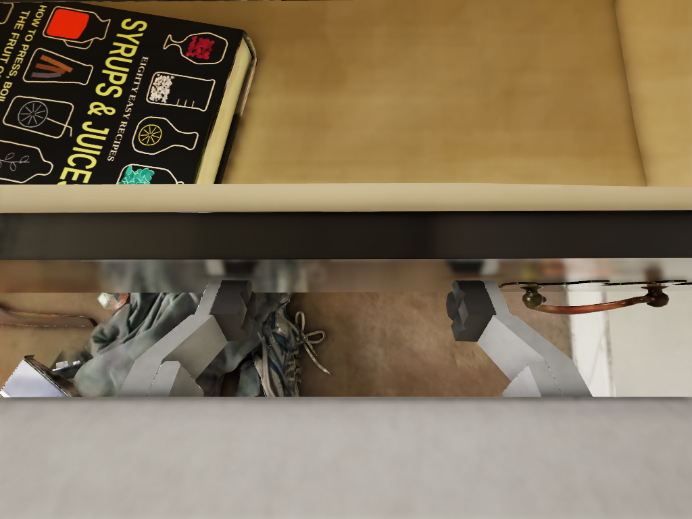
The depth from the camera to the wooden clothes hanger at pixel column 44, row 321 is 27.1 inches.
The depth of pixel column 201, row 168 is 7.7 inches.
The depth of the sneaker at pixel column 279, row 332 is 24.2 inches.
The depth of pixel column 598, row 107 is 9.1 inches.
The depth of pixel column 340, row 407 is 2.9 inches.
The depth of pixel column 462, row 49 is 9.4 inches.
